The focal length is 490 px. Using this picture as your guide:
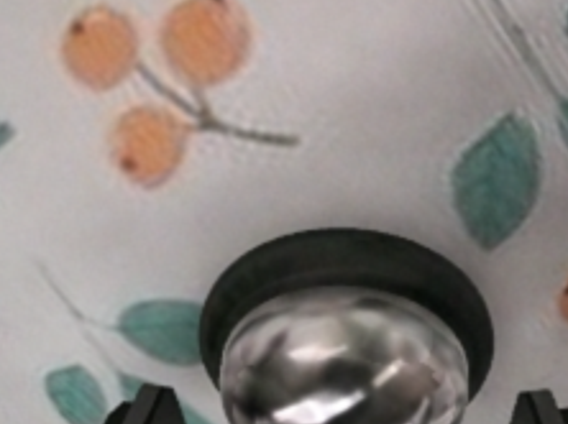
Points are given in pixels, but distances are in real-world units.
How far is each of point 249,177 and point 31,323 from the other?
0.103 metres

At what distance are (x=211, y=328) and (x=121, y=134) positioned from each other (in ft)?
0.186

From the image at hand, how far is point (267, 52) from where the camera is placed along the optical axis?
0.104 m

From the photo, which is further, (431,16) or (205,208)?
(205,208)

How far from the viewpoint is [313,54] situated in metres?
0.102

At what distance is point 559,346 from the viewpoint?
5.02 inches

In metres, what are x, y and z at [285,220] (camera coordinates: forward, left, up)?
(0.121, 0.000, -0.002)

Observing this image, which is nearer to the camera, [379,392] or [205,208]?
[379,392]

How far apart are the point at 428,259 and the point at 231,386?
0.057m

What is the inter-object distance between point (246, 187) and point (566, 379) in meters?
0.117

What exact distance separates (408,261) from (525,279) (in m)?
0.035

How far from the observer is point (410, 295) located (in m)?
0.115

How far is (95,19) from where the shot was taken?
0.107m

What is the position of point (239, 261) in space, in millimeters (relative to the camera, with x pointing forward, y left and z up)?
(125, 12, -13)

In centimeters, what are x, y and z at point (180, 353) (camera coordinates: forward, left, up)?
(14.7, 3.3, -4.5)

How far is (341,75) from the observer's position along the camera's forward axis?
10.3cm

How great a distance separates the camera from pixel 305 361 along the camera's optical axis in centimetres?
10.2

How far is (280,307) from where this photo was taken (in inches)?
4.47

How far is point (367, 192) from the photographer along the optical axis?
0.114 metres

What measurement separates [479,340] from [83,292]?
0.117 metres
